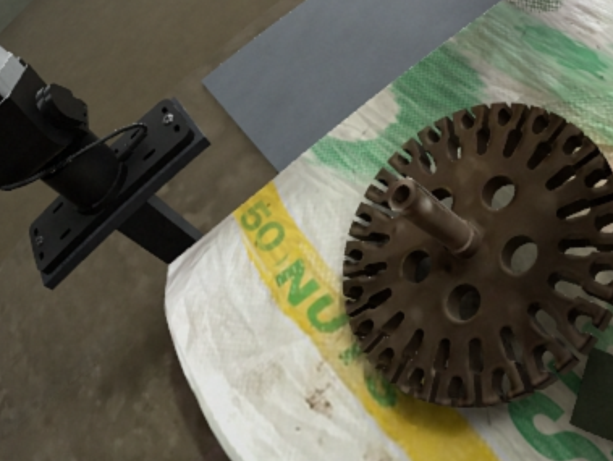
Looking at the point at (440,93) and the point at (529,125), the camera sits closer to the point at (529,125).
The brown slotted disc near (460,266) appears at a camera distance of 250 mm.
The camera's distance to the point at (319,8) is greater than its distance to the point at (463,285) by 723 mm.
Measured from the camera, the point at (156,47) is 1174 mm away.
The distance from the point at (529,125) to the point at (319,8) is 842 mm.
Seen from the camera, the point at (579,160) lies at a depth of 217 mm.
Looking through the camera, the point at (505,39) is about 357 mm away.
